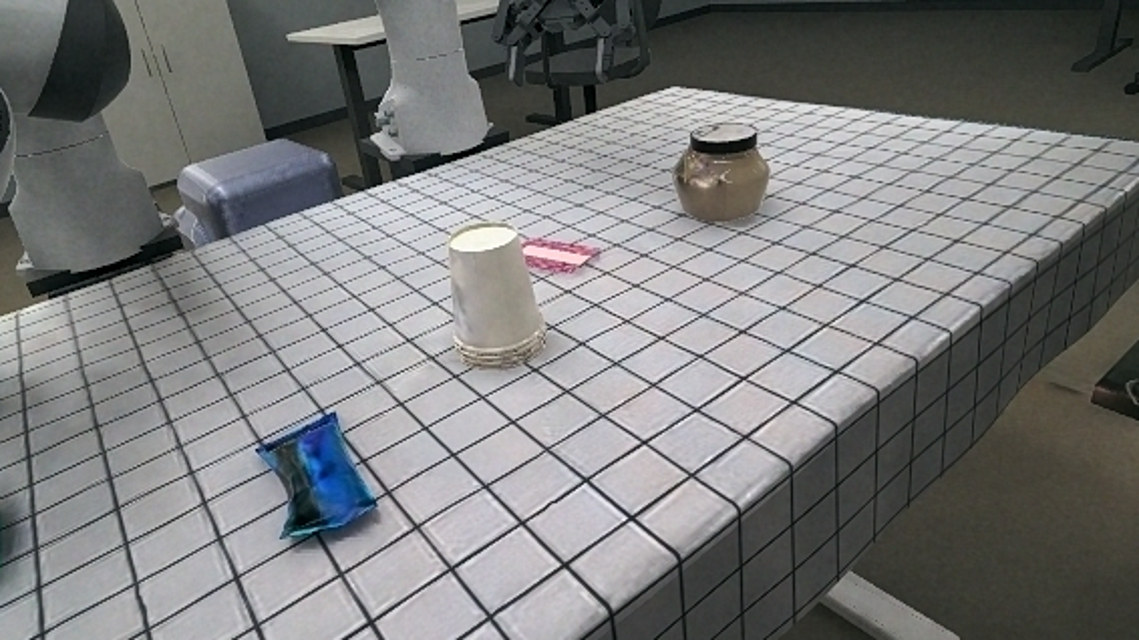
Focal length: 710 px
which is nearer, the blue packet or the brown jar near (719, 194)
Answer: The blue packet.
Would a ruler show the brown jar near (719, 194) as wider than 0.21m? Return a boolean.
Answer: False
